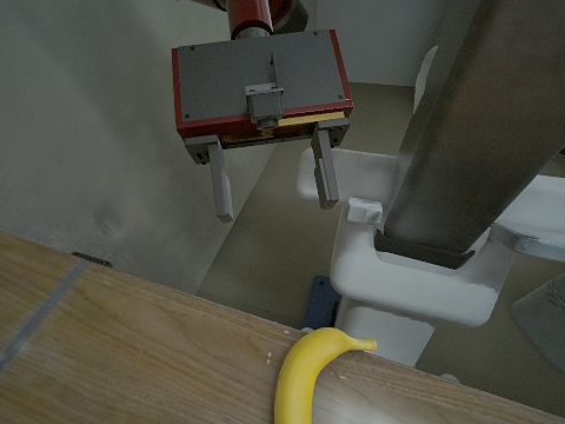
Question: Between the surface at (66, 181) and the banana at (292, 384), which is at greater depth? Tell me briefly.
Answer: The surface at (66, 181) is more distant.

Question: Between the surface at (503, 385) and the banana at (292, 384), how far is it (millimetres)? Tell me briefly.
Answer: Roughly 1197 millimetres.

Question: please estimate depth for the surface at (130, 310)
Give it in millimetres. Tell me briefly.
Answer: 357 millimetres or so.

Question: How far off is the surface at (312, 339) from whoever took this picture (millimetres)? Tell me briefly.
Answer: It's 303 millimetres away.

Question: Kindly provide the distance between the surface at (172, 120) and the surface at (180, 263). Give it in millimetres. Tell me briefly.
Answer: Around 558 millimetres.

